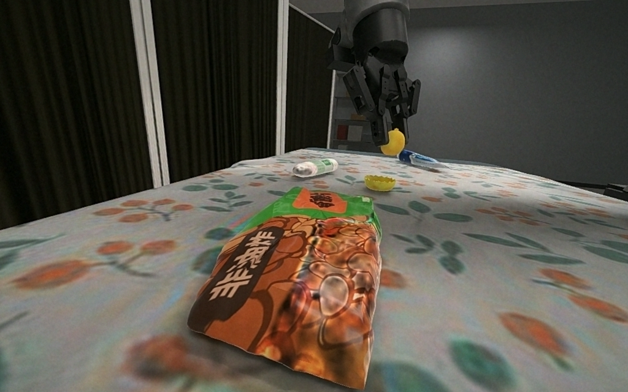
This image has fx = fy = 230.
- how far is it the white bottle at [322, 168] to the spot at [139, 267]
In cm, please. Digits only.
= 32.8
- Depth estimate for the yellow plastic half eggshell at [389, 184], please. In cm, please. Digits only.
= 34.6
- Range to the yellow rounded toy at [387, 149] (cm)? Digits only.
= 33.2
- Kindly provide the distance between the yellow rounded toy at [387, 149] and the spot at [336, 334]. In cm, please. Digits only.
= 28.7
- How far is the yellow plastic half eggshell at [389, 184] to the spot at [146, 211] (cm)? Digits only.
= 30.1
